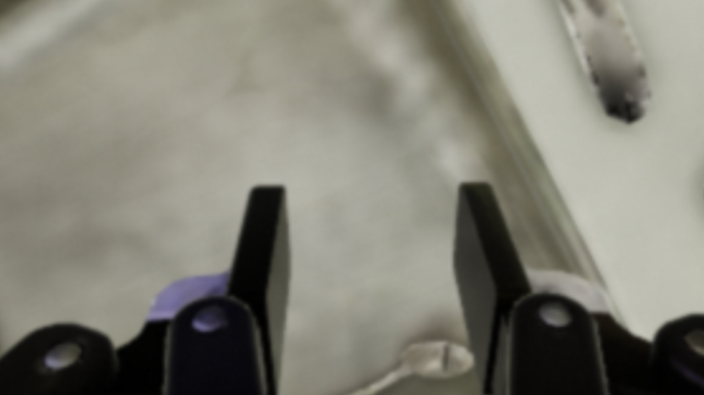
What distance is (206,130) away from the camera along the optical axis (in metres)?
0.350

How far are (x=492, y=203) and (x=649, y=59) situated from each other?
0.328ft

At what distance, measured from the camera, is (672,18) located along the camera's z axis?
0.188 m

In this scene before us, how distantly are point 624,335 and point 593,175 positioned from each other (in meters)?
0.125

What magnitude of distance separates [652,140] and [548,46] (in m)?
0.050

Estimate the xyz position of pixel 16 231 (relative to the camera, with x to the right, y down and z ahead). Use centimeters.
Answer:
(-18.5, 1.8, 38.2)

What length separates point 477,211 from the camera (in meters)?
0.125

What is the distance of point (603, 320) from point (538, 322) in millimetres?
15

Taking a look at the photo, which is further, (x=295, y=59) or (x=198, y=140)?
(x=198, y=140)

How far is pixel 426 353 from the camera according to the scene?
454mm

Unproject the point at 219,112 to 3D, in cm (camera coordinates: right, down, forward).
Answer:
(-6.7, -4.3, 34.5)

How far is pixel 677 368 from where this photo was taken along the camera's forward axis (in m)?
0.089

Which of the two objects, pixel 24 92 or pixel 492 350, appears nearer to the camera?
pixel 492 350

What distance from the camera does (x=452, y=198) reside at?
0.384m

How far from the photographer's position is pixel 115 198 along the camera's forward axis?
1.223ft

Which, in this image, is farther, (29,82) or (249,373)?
(29,82)

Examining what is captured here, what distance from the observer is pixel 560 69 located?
0.195 metres
